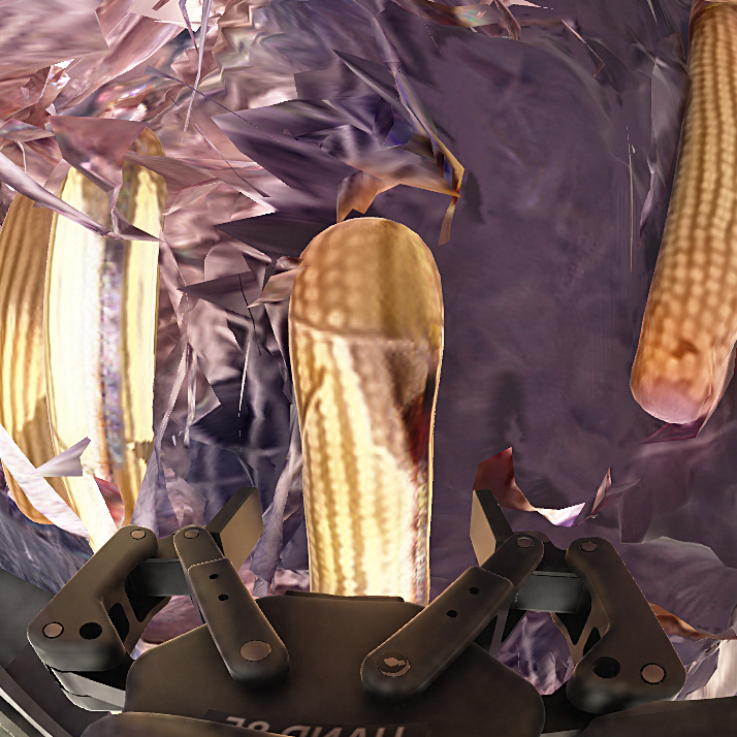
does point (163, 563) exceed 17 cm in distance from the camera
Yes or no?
no
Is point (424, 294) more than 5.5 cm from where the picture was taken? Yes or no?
yes
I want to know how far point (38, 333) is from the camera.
about 14.3 cm
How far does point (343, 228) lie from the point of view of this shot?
about 12.5 cm
